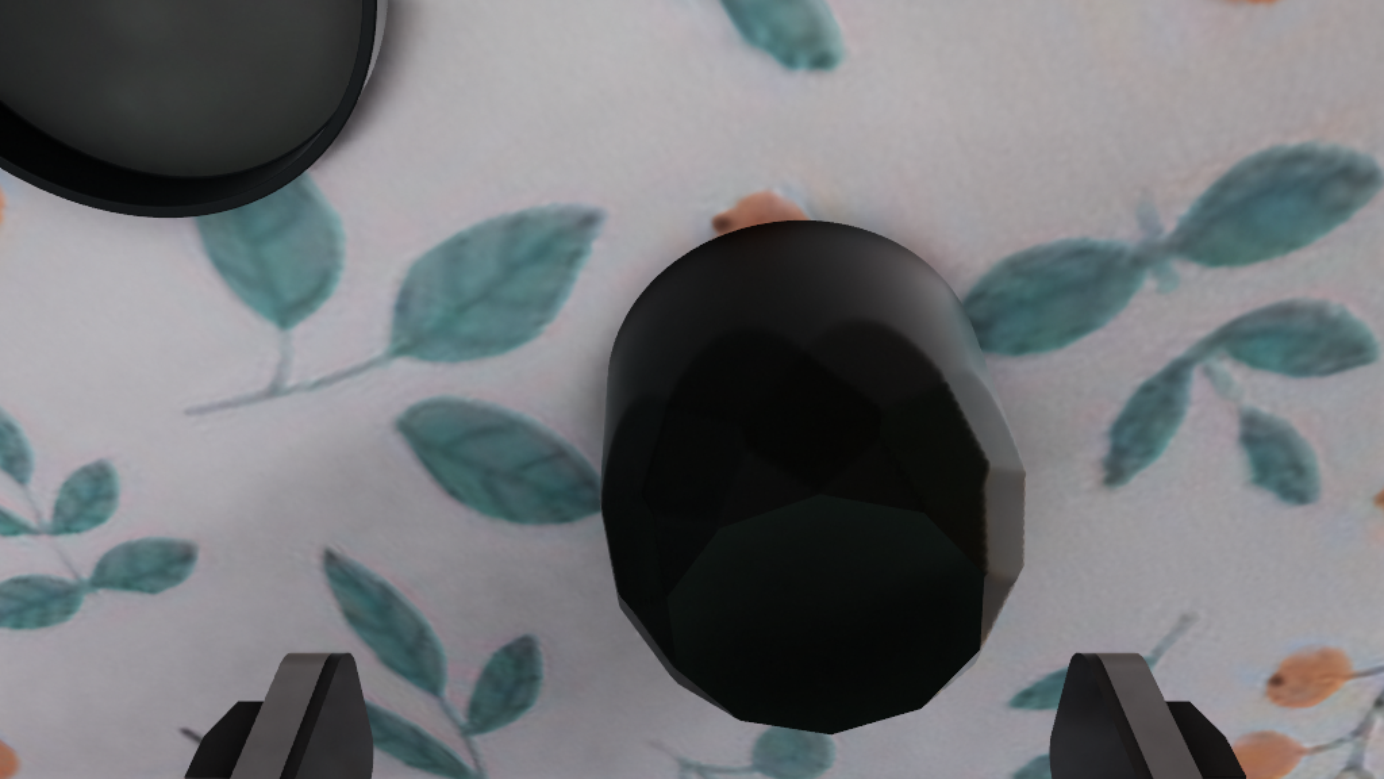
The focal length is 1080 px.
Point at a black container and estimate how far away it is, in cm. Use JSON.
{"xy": [853, 490], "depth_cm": 15.3}
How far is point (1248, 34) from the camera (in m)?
0.184
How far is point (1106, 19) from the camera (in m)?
0.183
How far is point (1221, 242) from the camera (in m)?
0.204
